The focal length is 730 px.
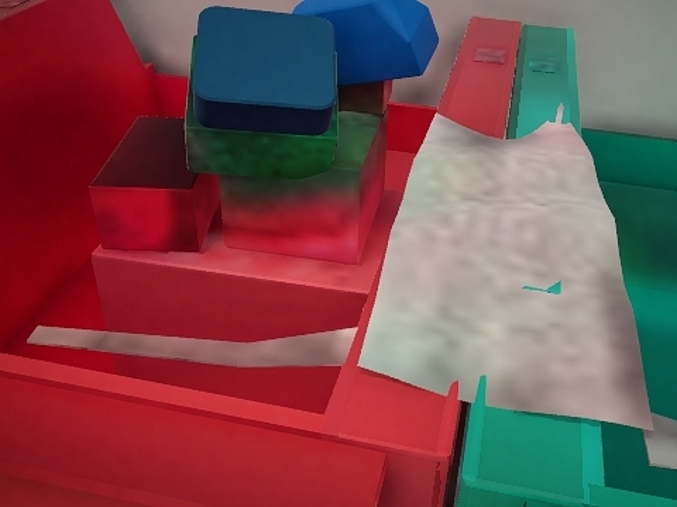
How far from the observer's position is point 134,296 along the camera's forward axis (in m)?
0.15

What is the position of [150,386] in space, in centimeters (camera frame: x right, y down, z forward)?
(-1.8, 1.3, 7.0)

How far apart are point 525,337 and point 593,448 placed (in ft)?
0.05

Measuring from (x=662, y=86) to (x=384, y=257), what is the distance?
148 millimetres

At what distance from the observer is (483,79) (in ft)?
0.46

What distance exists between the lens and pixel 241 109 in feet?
0.39

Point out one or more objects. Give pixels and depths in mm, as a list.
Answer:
- dark blue toy brick (267, 78): 119 mm

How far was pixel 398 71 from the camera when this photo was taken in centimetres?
13.8

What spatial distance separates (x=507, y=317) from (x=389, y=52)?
0.07 m

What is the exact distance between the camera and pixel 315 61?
0.12 metres

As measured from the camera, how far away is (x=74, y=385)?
0.231ft

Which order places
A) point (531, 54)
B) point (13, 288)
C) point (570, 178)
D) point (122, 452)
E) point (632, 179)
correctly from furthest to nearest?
1. point (632, 179)
2. point (13, 288)
3. point (531, 54)
4. point (570, 178)
5. point (122, 452)

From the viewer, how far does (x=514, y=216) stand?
92 millimetres

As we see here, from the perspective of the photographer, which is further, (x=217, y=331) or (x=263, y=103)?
(x=217, y=331)

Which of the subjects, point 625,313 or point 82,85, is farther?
point 82,85

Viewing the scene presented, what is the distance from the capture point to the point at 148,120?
165mm

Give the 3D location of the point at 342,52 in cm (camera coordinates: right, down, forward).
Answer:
(0.1, -3.9, 14.0)

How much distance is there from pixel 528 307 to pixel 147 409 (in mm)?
42
